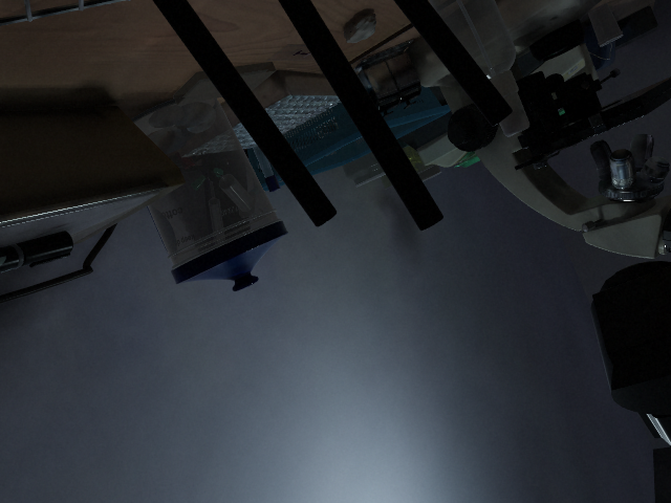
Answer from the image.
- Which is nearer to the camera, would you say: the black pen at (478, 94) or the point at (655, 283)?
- The black pen at (478, 94).
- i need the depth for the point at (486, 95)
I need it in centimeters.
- 17.3 centimeters.
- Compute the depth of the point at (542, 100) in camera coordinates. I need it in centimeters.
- 60.5 centimeters.
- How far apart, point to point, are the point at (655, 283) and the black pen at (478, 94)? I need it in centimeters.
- 38.4 centimeters.
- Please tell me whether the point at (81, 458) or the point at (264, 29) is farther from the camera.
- The point at (81, 458).
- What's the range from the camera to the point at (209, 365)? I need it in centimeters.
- 69.6 centimeters.
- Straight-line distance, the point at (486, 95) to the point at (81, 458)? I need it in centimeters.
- 52.0 centimeters.
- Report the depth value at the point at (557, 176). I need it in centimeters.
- 71.8 centimeters.
